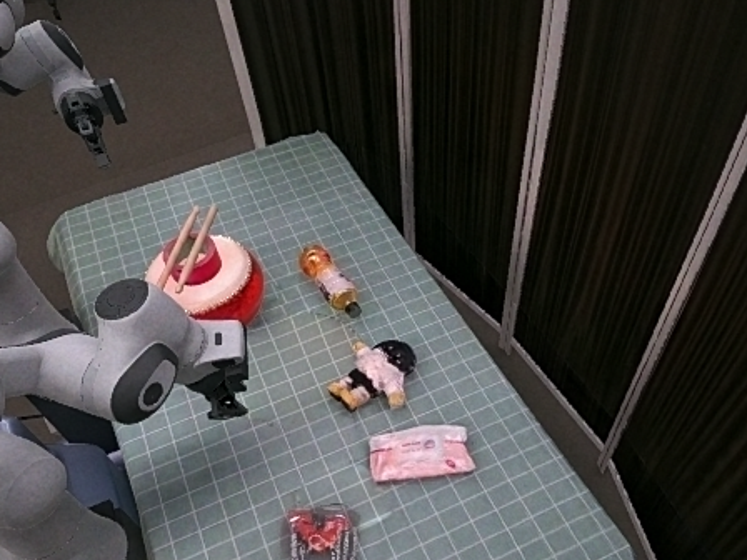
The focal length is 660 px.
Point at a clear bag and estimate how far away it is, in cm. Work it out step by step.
Location: (335, 545)
Opposite edges: (278, 540), (358, 540)
Span in pixels = 358 - 278 = 80 px
Physical span: about 13.5 cm
Distance = focal length * physical span / span in pixels = 660 * 13.5 / 80 = 111.4 cm
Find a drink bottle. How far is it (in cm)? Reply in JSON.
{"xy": [345, 294], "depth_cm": 138.8}
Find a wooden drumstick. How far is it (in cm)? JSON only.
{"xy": [212, 212], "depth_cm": 134.5}
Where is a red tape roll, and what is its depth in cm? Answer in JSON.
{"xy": [210, 252], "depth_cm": 129.6}
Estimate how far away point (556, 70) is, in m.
1.42
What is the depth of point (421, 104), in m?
1.89
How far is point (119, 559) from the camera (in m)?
1.10
